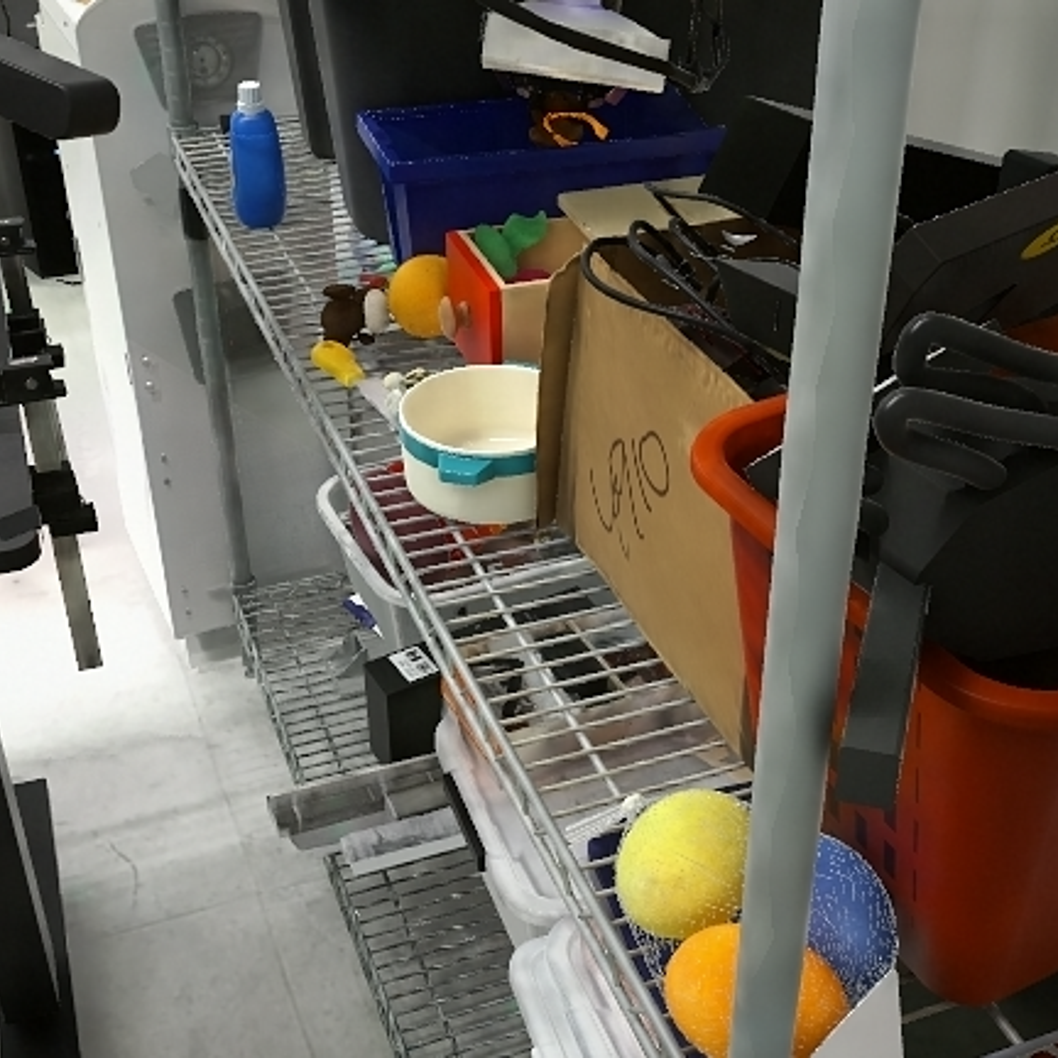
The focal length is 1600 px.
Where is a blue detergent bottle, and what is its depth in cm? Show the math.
Location: (265, 177)
Endpoints: (258, 112), (258, 227)
Size in the image = 227 - 112 = 115 px
Physical size: about 10.3 cm
Distance = focal length * physical size / size in the image = 1600 * 10.3 / 115 = 143.3 cm
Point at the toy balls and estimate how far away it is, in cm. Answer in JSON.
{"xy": [682, 885], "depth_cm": 72.5}
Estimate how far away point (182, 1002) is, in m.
1.652
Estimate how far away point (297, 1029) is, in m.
1.624
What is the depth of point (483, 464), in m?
1.019
